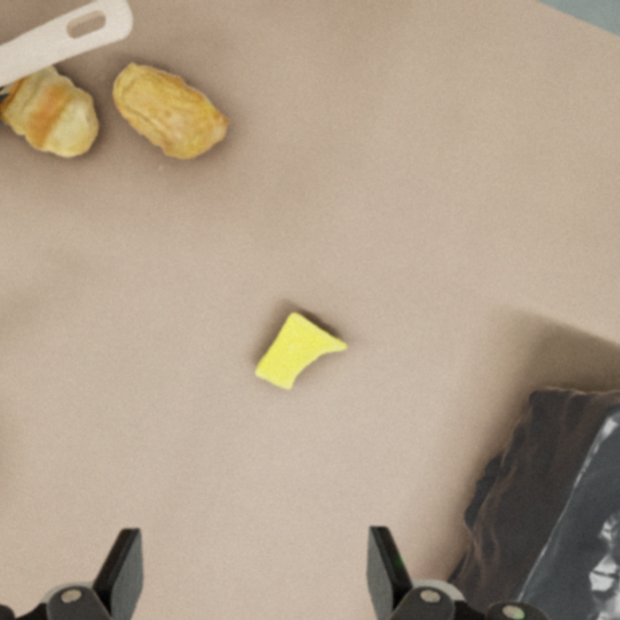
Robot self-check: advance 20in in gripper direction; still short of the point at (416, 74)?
no
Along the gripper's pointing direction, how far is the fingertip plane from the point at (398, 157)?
11.9in
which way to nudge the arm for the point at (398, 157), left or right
right
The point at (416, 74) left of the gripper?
no
